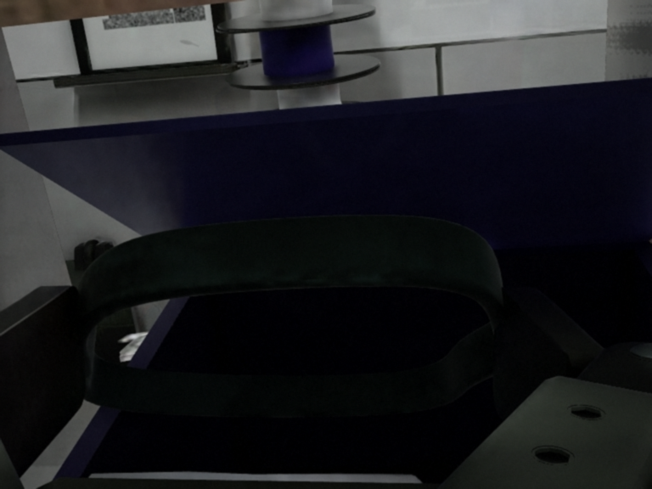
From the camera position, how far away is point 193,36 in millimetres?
1170

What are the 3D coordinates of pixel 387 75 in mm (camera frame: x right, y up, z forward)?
(98, 269, 1176)

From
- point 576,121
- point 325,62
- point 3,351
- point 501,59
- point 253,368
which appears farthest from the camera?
point 501,59

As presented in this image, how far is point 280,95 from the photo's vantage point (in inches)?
38.48

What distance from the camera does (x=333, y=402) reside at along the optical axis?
19.7cm

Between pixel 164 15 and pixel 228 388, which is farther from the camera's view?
pixel 164 15

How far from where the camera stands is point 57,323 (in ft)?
0.389

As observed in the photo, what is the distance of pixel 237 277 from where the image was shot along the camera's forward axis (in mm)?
108

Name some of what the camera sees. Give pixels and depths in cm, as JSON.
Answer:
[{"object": "filament spool", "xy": [291, 62], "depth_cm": 93.6}]

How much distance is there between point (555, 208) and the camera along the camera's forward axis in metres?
0.228

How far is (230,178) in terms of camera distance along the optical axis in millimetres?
194

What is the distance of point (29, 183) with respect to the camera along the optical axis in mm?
379

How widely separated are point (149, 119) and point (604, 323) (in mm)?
1105

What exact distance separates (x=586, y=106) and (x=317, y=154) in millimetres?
62

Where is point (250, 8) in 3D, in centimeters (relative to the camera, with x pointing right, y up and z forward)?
(-12.1, 37.6, 116.9)

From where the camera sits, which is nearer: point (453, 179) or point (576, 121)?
point (576, 121)

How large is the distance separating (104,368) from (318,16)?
801 millimetres

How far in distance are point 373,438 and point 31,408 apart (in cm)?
22.4
